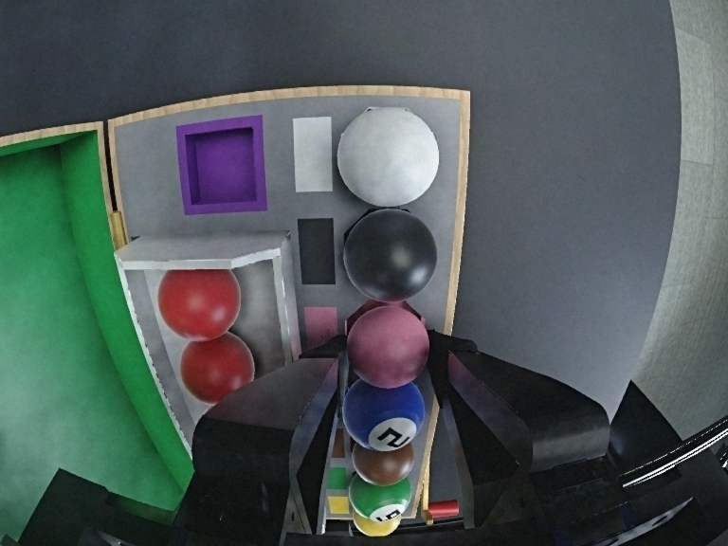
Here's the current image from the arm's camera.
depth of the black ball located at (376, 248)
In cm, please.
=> ~10 centimetres
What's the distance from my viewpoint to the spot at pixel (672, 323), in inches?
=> ~42 inches
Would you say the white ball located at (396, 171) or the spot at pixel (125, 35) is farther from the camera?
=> The spot at pixel (125, 35)
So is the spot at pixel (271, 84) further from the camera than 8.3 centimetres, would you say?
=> Yep
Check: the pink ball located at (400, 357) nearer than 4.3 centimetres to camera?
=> Nope
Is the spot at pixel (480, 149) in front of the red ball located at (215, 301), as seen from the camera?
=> Nope
